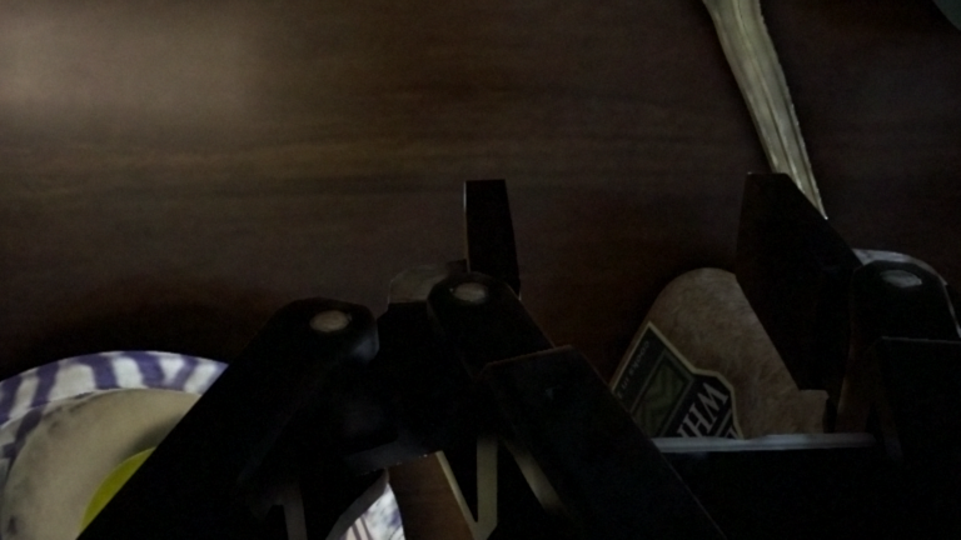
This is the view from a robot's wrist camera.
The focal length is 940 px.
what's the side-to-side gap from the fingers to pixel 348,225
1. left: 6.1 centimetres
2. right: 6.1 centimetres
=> 1. left: 6.1 centimetres
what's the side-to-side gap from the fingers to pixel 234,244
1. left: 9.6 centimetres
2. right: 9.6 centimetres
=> 1. left: 9.6 centimetres
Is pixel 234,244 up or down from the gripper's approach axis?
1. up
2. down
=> 2. down
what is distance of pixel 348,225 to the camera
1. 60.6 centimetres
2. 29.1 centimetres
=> 2. 29.1 centimetres
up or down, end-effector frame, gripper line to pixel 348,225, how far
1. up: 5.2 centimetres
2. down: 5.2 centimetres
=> 2. down: 5.2 centimetres
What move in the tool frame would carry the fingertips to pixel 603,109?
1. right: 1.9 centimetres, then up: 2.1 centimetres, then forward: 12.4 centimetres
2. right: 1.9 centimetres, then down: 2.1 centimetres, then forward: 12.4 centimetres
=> 2. right: 1.9 centimetres, then down: 2.1 centimetres, then forward: 12.4 centimetres
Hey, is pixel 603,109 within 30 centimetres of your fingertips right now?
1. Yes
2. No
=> 1. Yes
